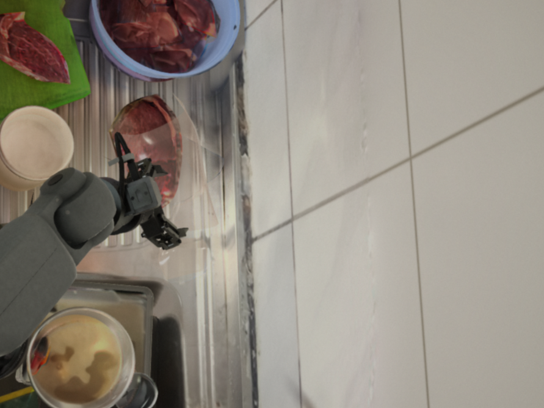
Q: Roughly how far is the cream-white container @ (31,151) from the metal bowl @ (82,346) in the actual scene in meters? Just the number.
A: 0.31
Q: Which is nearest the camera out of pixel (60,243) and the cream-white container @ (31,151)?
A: pixel (60,243)
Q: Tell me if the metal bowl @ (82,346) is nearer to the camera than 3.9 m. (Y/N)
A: Y.
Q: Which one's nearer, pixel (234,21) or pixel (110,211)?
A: pixel (110,211)
